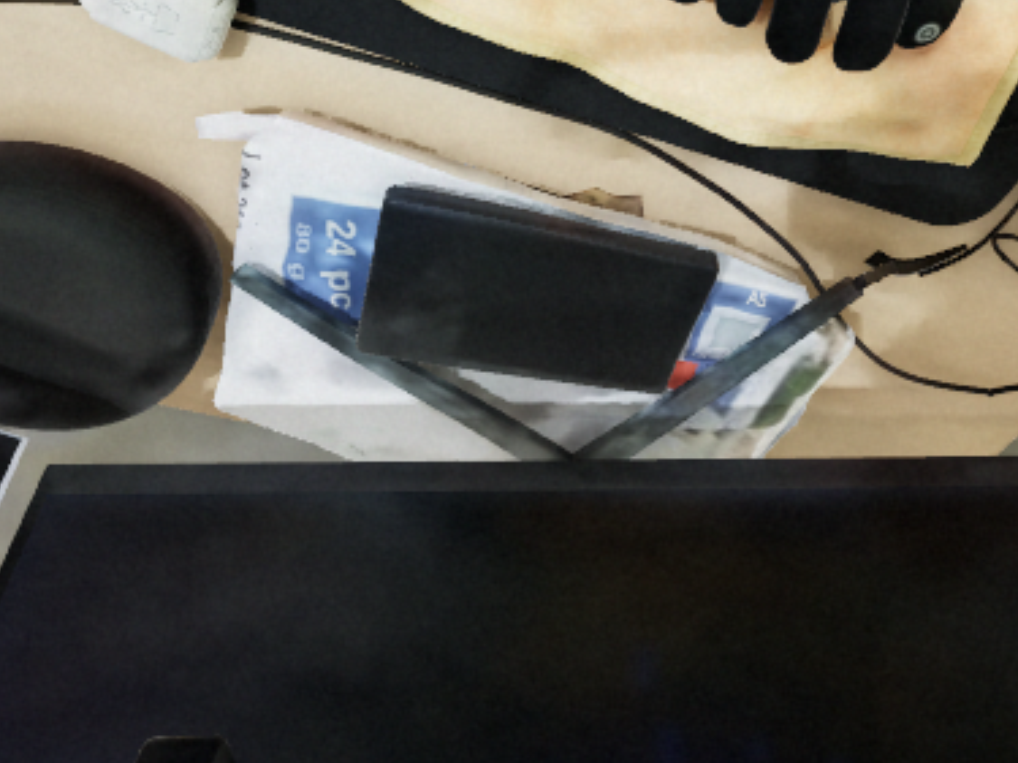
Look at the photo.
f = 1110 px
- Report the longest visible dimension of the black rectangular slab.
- 16.7 cm
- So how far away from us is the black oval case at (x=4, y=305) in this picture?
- 55.8 cm
